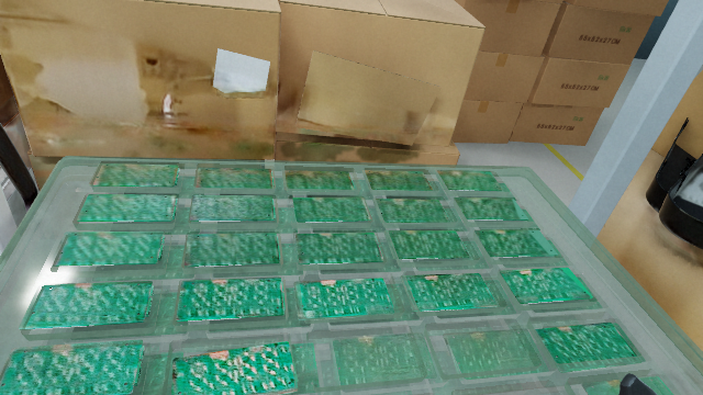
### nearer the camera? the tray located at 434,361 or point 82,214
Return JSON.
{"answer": "tray located at 434,361"}

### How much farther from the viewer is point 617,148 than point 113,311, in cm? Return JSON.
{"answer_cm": 18.1}

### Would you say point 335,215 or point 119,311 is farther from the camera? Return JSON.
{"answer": "point 335,215"}

